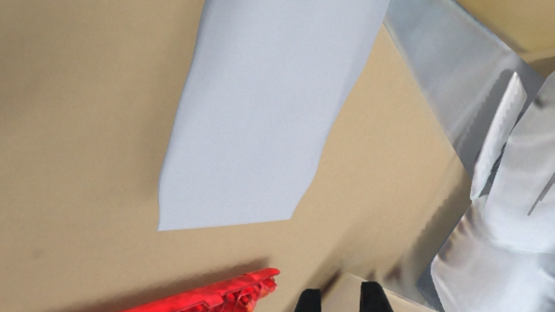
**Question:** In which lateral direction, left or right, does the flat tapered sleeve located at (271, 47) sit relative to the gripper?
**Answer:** Left.

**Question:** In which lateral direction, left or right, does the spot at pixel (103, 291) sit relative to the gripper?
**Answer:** Left.

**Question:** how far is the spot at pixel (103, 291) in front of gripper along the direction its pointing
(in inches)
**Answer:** Around 3.3 inches.

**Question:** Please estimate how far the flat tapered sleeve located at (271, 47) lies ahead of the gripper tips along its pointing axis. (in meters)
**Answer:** Around 0.110 meters.

